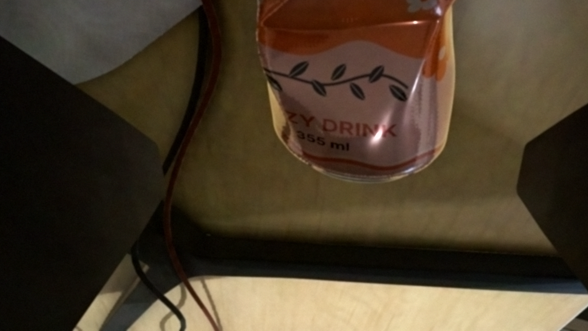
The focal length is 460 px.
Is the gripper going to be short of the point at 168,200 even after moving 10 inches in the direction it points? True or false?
false
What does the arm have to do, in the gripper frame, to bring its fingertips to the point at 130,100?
left by 4.3 inches, down by 1.6 inches, forward by 5.6 inches
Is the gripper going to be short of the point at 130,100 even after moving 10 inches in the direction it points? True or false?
false
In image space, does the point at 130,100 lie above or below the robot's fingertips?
above
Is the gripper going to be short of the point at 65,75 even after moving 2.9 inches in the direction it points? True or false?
true
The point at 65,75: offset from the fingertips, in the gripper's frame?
left by 5.3 inches, down by 0.9 inches, forward by 5.3 inches
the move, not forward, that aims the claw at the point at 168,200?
left by 3.9 inches, down by 4.1 inches
